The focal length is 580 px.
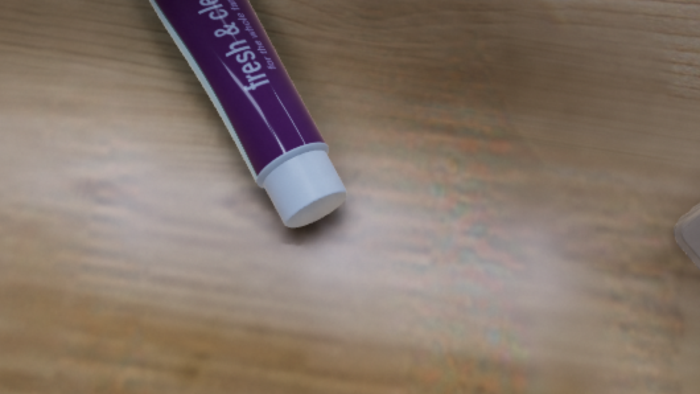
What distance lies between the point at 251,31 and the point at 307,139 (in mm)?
50

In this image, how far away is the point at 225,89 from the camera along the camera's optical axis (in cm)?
21.0

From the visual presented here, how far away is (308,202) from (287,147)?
2.1 centimetres

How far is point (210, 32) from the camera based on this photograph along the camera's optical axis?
215 millimetres

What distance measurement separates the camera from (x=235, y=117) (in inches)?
8.21

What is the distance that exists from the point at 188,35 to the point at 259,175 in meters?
0.06

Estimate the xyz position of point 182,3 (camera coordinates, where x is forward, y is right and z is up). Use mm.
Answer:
(221, -63, 73)

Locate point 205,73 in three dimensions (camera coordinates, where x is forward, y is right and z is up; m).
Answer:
(0.215, -0.053, 0.045)

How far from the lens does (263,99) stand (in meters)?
0.21

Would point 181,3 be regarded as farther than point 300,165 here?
Yes

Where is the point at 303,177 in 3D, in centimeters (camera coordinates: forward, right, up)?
(20.0, -1.6, 0.7)

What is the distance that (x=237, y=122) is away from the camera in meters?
0.21

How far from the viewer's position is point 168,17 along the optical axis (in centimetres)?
22.3

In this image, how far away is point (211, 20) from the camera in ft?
0.71

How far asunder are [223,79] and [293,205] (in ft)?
0.17

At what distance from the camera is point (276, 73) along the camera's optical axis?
0.21 metres

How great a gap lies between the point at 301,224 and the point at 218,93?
56 mm

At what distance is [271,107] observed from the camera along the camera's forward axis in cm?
20.5
